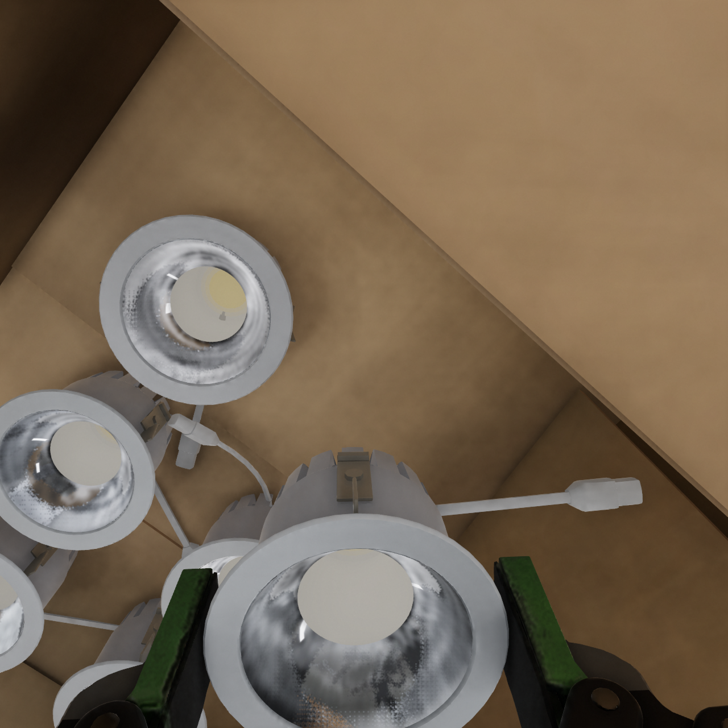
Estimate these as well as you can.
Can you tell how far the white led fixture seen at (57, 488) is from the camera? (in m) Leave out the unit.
0.237

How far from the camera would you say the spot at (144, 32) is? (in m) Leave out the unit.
0.206

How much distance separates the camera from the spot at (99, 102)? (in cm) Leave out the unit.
21.4

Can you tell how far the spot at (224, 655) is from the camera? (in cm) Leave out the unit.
12.7

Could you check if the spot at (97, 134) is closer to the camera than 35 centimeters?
yes

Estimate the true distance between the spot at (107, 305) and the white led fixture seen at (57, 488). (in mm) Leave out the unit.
86

